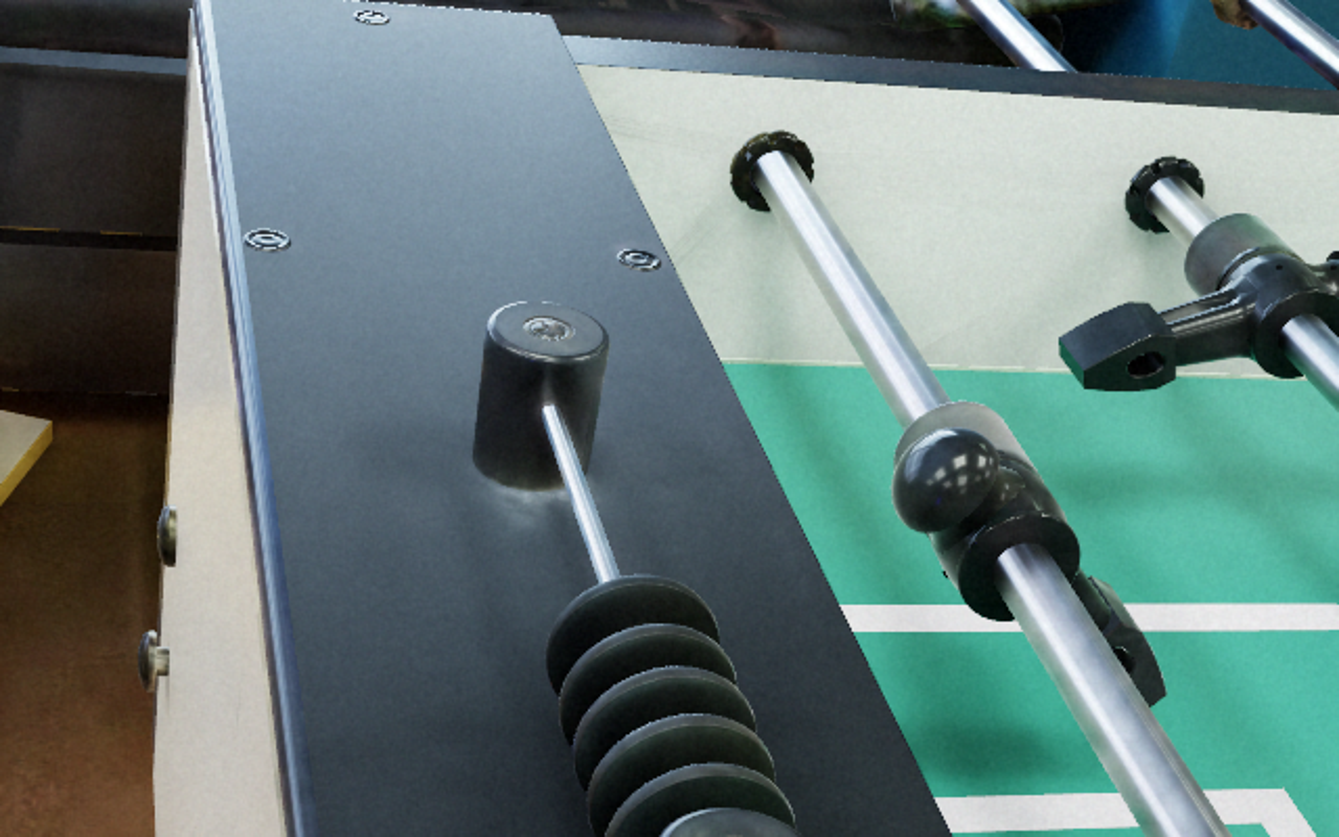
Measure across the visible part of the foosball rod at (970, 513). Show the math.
Physical span ~ 3.3 cm
Edge pixels: (931, 540), (1035, 471)
Span in pixels = sqrt((1035 - 931)**2 + (540 - 471)**2) = 125 px
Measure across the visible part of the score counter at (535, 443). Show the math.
Physical span ~ 2.6 cm
Edge pixels: (473, 446), (593, 441)
Span in pixels = sqrt((593 - 473)**2 + (446 - 441)**2) = 120 px
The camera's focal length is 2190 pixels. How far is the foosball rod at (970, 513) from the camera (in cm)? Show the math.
Distance from the camera = focal length * physical span / span in pixels = 2190 * 3.3 / 125 = 57.8 cm
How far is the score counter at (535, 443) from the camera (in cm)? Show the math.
Distance from the camera = focal length * physical span / span in pixels = 2190 * 2.6 / 120 = 47.5 cm
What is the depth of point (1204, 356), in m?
0.708
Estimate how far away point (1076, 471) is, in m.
0.759
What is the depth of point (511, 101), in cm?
66.0
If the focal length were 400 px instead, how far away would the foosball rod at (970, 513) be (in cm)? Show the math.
Distance from the camera = focal length * physical span / span in pixels = 400 * 3.3 / 125 = 10.6 cm
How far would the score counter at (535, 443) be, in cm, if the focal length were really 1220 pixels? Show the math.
Distance from the camera = focal length * physical span / span in pixels = 1220 * 2.6 / 120 = 26.4 cm
